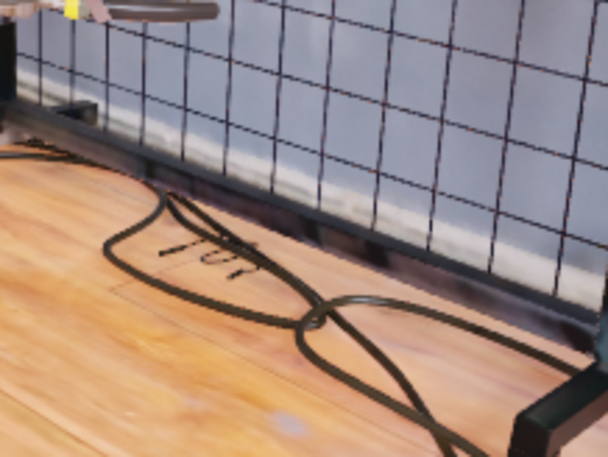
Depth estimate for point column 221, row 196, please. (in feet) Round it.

The distance between the lens and point column 221, row 196 is 4 feet.

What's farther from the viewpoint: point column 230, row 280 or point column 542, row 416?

From the camera's viewpoint, the farther of point column 230, row 280 and point column 542, row 416 is point column 230, row 280.

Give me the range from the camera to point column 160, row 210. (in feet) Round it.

The camera sees point column 160, row 210 at a depth of 5 feet.

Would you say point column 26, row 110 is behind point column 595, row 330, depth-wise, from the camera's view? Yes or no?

yes

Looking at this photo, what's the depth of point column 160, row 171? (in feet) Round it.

Point column 160, row 171 is at a depth of 4 feet.

